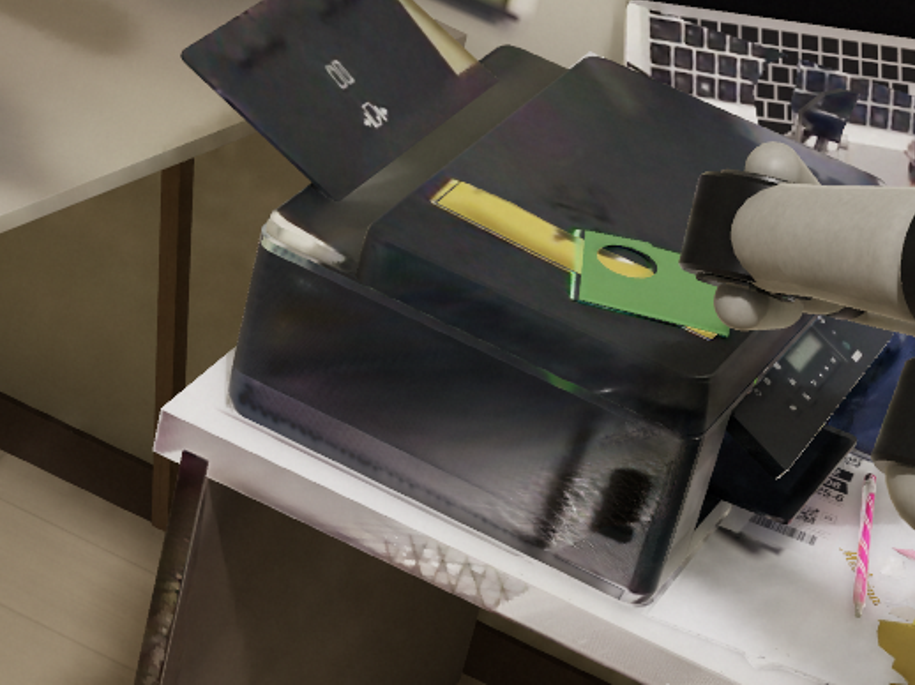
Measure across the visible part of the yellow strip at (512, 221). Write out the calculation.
Physical size ~ 11.4 cm
Endpoints: (450, 190), (582, 256)
Apparent size = sqrt((582 - 450)**2 + (256 - 190)**2) = 148 px
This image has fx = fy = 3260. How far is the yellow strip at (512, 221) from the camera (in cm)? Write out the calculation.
Depth = focal length * physical size / apparent size = 3260 * 11.4 / 148 = 251.1 cm
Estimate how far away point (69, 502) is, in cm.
354.7
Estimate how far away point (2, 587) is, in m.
3.397
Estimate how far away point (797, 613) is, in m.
2.401
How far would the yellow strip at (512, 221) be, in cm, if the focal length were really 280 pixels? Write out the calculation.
Depth = focal length * physical size / apparent size = 280 * 11.4 / 148 = 21.6 cm
